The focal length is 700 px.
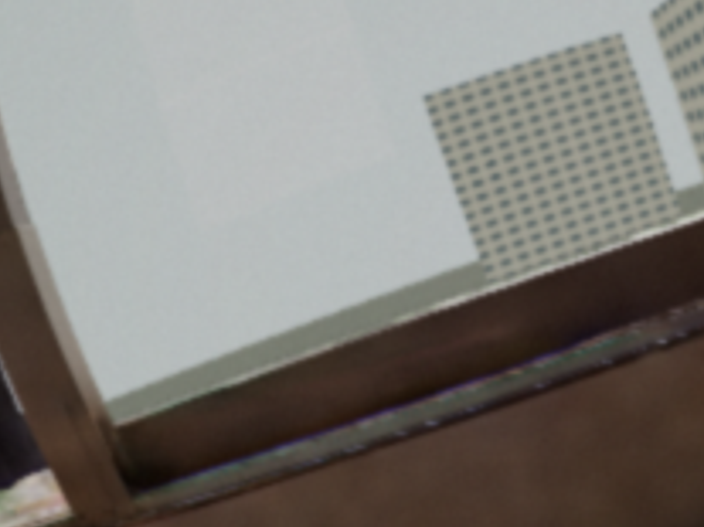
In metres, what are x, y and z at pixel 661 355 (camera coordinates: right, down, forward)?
(0.192, 0.058, 0.408)

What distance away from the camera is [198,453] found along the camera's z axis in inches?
20.32

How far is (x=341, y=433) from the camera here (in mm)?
472

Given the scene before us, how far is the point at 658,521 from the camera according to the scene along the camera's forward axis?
42.2 centimetres

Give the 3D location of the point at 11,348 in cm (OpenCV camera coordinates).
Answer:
(-26.8, 6.0, 50.7)

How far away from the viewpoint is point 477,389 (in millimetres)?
449

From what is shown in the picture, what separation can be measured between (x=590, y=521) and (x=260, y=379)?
249 millimetres

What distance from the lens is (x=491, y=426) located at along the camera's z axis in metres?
0.433

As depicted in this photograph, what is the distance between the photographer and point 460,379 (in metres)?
0.474

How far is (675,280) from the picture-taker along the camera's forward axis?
439 millimetres

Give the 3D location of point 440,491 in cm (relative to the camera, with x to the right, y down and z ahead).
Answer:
(5.4, 15.0, 44.5)

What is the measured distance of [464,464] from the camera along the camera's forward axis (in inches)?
17.30

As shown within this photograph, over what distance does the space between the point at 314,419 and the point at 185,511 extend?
0.117m

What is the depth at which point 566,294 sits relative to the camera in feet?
1.486
